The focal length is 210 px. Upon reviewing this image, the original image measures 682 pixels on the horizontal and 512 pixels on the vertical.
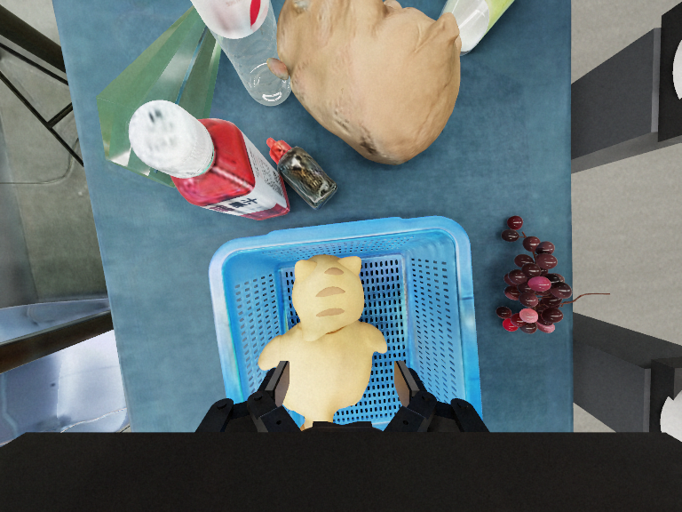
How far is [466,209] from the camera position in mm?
309

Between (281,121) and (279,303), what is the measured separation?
261 millimetres

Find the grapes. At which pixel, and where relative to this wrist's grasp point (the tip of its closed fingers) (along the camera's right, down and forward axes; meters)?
(535, 278), offset (0.234, -0.066, 0.077)

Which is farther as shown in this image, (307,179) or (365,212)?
(365,212)

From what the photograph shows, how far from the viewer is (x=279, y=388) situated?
0.466ft

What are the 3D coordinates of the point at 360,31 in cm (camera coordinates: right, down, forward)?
(1.6, -18.2, 17.0)

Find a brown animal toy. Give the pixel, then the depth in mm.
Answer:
(404, 57), 172 mm

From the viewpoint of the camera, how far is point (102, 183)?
0.996 ft

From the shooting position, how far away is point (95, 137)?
0.979 ft

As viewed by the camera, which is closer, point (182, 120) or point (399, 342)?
point (182, 120)

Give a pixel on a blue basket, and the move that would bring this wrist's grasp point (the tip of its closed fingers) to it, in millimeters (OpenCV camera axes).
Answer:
(238, 262), offset (-111, -86, 49)

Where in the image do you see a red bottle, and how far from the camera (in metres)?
[234, 177], 0.157 metres

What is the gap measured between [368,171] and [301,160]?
0.316 feet

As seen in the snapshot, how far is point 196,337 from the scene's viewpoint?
1.056 ft

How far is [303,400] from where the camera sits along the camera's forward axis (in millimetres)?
232

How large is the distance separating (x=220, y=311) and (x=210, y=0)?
25.9 cm

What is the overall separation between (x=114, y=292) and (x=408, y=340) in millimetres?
450

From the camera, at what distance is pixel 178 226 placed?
309 mm

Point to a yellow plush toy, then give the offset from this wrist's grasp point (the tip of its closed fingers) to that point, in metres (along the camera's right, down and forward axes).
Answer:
(328, 374), offset (-0.014, 0.033, 0.048)

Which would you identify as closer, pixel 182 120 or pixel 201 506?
pixel 201 506

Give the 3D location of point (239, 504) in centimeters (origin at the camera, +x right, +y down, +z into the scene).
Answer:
(-1.0, 2.5, 2.1)

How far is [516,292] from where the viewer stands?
27.3 cm
